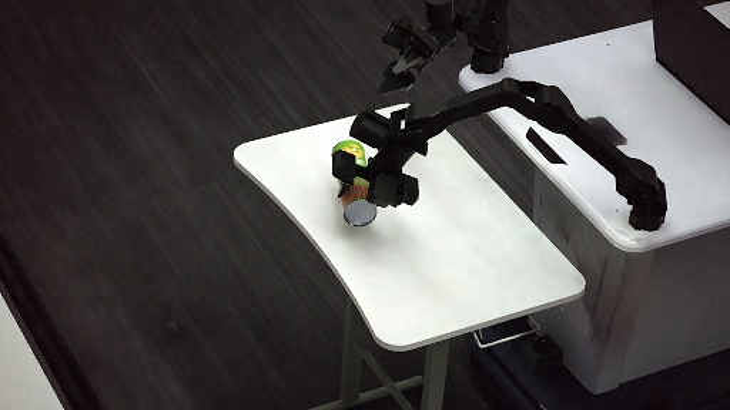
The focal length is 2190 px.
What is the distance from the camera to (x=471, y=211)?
14.724 feet

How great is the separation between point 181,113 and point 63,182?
0.442m

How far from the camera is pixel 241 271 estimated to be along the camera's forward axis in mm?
5345

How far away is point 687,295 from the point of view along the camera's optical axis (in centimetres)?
481.2

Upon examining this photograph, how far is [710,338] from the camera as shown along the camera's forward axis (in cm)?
494.5

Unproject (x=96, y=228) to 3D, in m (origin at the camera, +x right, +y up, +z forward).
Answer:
(-0.669, -0.059, 5.445)

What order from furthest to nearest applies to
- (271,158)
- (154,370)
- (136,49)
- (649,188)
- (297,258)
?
(136,49) → (297,258) → (154,370) → (271,158) → (649,188)

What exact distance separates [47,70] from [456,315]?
214.9 cm

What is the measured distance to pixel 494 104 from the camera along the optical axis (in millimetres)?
4176

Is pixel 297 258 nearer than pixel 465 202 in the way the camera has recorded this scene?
No

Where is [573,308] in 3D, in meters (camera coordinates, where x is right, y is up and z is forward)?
(0.460, -0.227, 4.816)

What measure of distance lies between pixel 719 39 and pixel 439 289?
31.78 inches

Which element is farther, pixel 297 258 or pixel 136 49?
pixel 136 49

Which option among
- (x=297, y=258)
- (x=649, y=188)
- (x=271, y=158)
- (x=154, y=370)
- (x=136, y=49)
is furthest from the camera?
(x=136, y=49)

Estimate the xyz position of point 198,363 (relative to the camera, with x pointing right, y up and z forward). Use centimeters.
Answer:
(-38.4, -36.8, 506.0)

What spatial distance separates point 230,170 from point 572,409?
130.5 cm

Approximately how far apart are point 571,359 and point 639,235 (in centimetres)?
64.7

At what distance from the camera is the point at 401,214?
4465mm

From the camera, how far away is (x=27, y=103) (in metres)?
5.867

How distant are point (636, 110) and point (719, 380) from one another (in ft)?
2.231

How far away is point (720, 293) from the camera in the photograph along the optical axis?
486.7cm

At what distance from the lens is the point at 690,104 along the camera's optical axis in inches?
185.18
